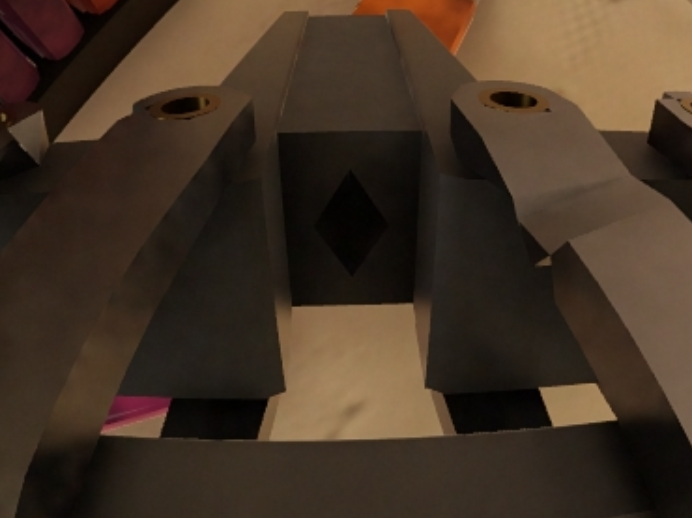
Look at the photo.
Of the point at (96, 425) and the point at (477, 350), the more distant from the viewpoint is the point at (477, 350).
Measured from the camera, the farther of the point at (464, 17) and the point at (545, 507) is the point at (464, 17).
The front-to-back separation from the point at (77, 371) back to the point at (401, 30) is 6.4 cm.
The depth of the point at (45, 268) is 2.8 cm.
